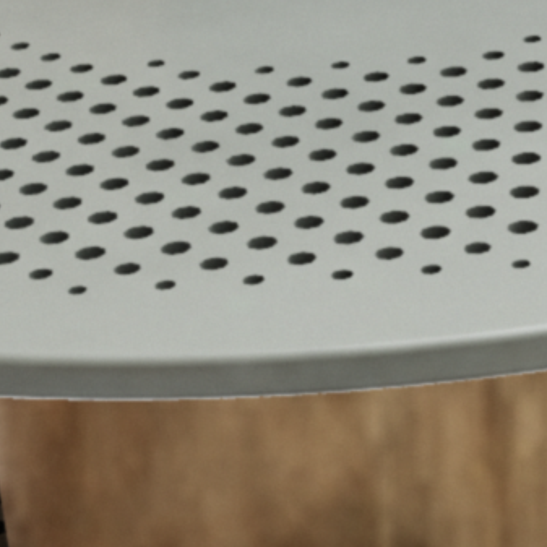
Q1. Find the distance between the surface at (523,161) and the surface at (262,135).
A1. 22 mm

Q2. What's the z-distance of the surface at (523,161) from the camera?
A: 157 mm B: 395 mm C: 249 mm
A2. C

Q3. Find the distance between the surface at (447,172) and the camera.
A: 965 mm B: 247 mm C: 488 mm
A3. B

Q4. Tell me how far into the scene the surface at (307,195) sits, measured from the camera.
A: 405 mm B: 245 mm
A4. B

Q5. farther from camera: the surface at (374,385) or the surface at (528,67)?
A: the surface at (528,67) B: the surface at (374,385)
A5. A

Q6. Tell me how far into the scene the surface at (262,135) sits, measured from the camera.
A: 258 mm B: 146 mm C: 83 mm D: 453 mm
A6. A

